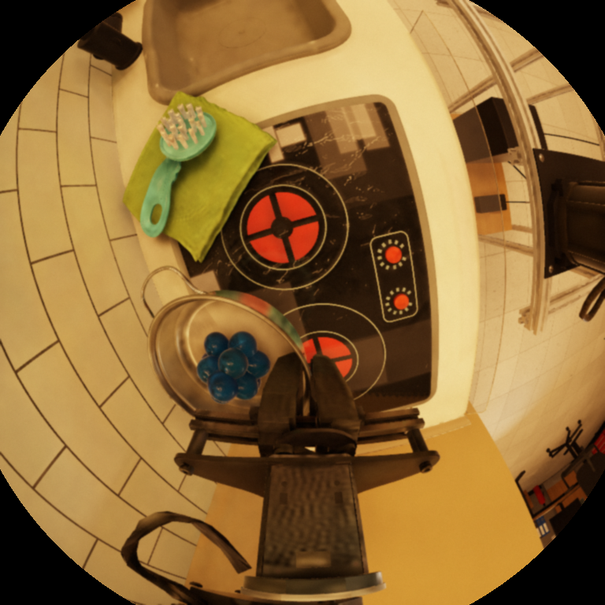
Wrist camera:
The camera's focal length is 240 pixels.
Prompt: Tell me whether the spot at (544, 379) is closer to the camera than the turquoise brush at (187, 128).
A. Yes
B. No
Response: B. No

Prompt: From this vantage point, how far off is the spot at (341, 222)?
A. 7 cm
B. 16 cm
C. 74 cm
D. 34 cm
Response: B. 16 cm

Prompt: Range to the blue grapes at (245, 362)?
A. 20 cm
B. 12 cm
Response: B. 12 cm

